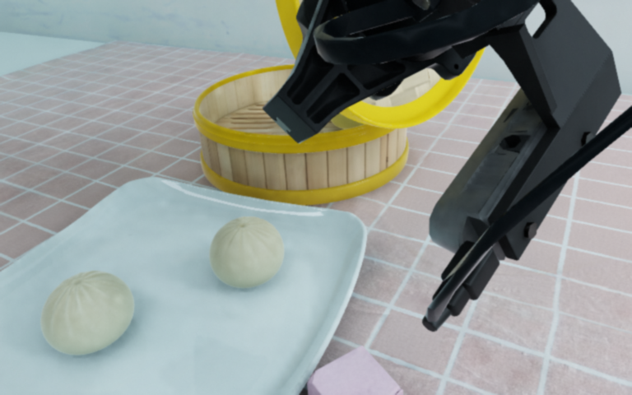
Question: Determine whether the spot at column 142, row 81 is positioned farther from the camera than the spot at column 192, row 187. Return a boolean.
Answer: True

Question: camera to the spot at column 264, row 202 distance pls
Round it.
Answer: ~0.41m.

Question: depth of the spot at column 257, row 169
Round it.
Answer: ~0.43m.

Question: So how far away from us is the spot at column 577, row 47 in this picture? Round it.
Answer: ~0.17m.

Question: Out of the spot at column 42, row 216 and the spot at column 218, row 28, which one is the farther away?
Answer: The spot at column 218, row 28.

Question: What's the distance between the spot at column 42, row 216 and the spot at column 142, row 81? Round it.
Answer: ~0.40m.

